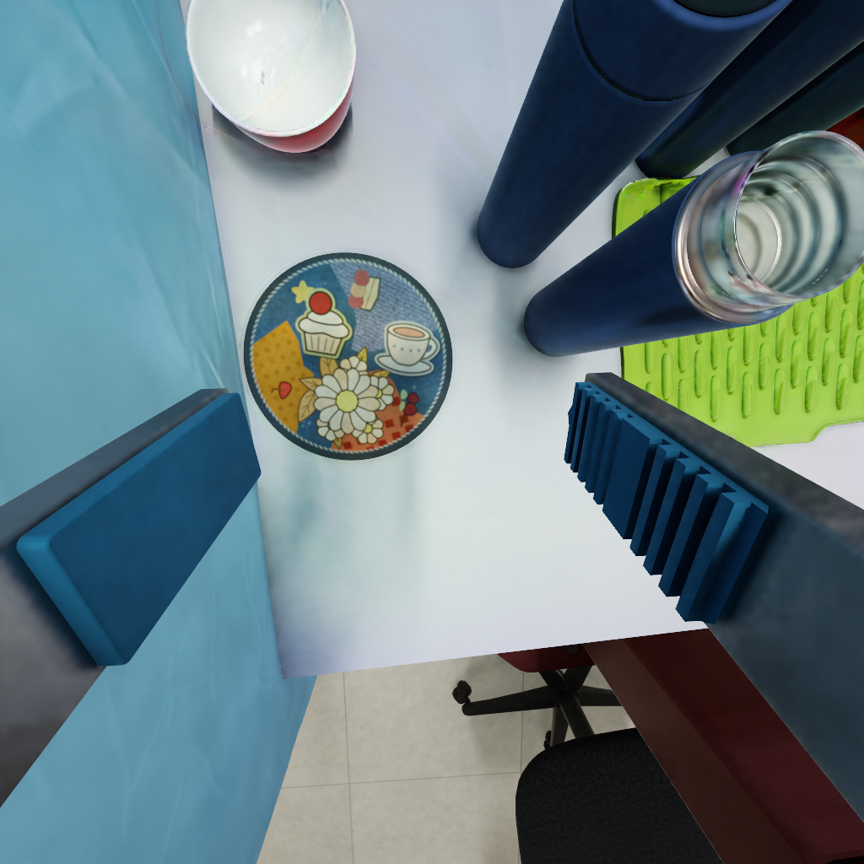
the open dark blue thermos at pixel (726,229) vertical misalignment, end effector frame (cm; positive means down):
-4.5
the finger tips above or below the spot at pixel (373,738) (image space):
above
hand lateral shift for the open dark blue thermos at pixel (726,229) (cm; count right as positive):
+10.6
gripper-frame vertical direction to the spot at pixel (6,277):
up
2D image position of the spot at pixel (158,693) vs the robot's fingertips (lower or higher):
lower
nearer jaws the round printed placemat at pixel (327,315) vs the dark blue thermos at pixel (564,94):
dark blue thermos
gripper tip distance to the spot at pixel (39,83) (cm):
21.1
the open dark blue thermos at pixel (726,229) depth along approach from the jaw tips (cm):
5.6
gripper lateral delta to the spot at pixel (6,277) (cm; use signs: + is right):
-14.4
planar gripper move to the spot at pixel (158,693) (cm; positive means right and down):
-14.1, +17.5
